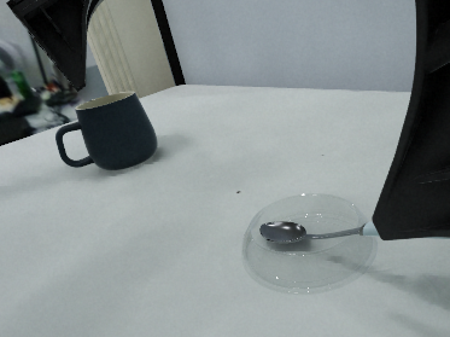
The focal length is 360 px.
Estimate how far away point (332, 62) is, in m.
0.631
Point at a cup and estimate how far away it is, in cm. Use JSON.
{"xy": [106, 123], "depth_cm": 44.9}
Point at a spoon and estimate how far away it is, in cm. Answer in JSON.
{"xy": [282, 234], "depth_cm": 26.9}
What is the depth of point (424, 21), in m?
0.097
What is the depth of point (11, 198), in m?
0.479
